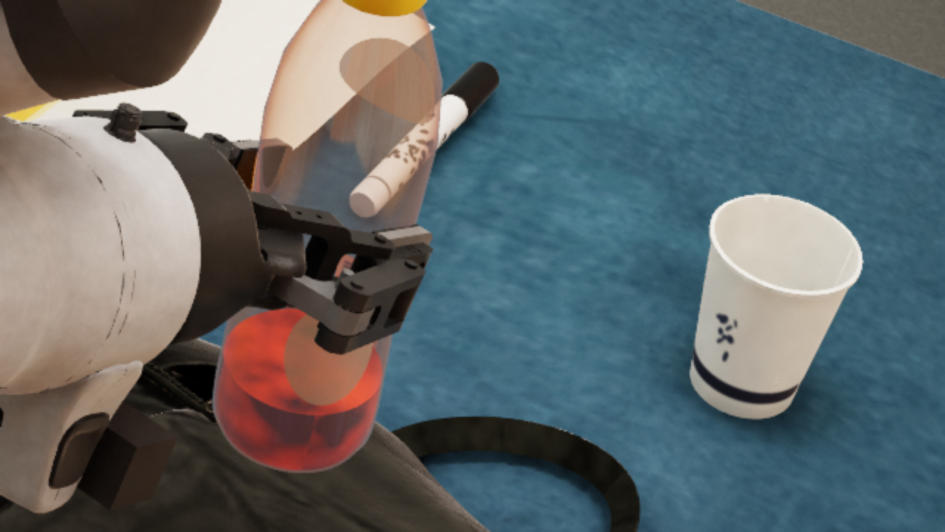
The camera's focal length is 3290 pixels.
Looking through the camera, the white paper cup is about 5.3ft away.
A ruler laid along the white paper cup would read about 0.4ft.
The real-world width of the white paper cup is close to 0.2ft.
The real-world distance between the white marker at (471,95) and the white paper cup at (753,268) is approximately 0.7ft.
